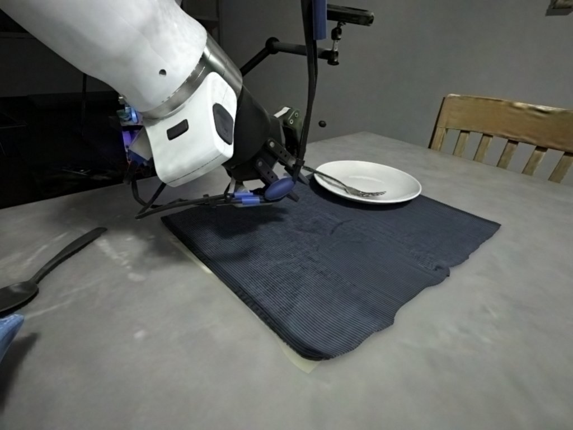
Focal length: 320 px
Prompt: what depth is the spoon seen at <14, 297> at
Response: About 12.6 inches.

Prompt: Say the depth of the point at <187, 118>.
Response: Maybe 9.5 inches.

Prompt: For this image, determine the depth of the chair seen at <510, 126>.
Response: Depth: 33.5 inches.

Prompt: What distance is the fork seen at <354, 191> from the camera at?
Response: 22.3 inches from the camera.

